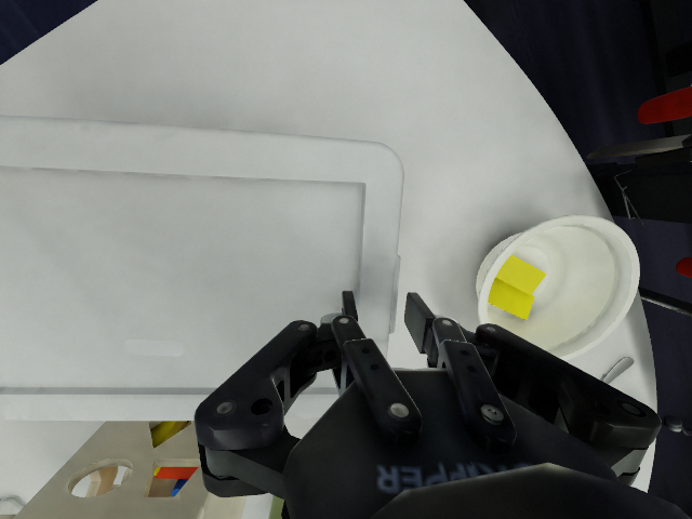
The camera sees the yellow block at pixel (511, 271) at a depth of 29.1 cm.
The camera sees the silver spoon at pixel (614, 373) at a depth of 35.3 cm.
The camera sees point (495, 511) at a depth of 3.3 cm.
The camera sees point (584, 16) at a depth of 87.7 cm.
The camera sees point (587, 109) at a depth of 95.9 cm.
